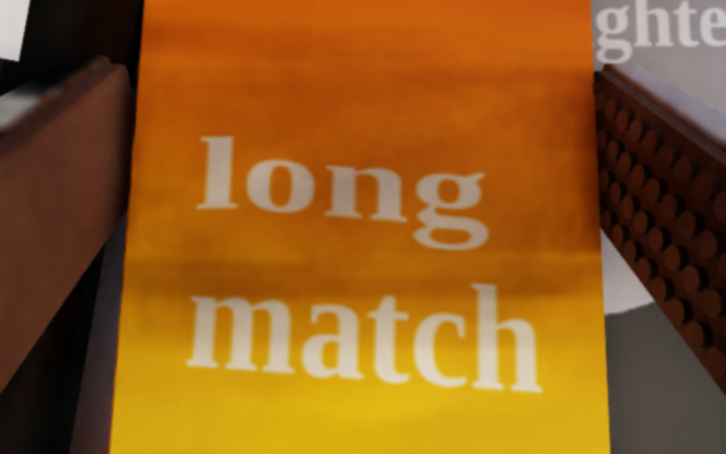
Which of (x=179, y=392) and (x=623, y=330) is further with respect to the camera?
(x=623, y=330)

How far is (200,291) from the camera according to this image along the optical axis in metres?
0.08

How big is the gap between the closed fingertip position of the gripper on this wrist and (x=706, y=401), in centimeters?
9.1

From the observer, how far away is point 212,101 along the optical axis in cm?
8.0

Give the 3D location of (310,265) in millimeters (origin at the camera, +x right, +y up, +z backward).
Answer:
(-8, -6, -77)

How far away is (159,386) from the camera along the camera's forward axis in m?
0.07

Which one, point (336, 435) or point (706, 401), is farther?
point (706, 401)

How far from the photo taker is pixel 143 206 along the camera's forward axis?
77 millimetres

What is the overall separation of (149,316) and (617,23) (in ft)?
0.37

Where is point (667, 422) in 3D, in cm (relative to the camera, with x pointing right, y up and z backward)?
(6.0, -3.9, -10.2)

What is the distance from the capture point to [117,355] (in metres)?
0.07

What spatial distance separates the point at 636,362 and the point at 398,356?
5.8cm

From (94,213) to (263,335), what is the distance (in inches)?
1.14

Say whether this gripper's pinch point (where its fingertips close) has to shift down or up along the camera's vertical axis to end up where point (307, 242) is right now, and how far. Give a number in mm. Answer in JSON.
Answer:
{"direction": "down", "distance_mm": 26}

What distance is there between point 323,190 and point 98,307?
5.3cm

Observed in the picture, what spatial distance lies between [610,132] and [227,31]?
0.201 feet

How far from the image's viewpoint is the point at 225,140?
0.260 ft

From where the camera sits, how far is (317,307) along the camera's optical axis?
0.249 feet

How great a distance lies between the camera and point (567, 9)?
0.08 m

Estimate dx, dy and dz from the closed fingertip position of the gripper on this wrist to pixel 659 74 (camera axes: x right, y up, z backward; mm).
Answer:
(66, 10, -15)

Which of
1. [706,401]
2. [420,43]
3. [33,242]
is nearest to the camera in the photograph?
[33,242]

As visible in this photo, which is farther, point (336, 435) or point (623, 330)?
point (623, 330)

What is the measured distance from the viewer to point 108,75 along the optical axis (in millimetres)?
76

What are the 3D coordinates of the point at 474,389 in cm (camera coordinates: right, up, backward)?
(1.6, -2.3, -7.5)

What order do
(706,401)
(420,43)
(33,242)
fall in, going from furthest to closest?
1. (706,401)
2. (420,43)
3. (33,242)

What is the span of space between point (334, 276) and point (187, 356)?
0.02m

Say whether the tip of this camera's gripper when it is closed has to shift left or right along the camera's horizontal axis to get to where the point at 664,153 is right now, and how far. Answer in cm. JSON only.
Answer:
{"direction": "right", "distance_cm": 3.8}
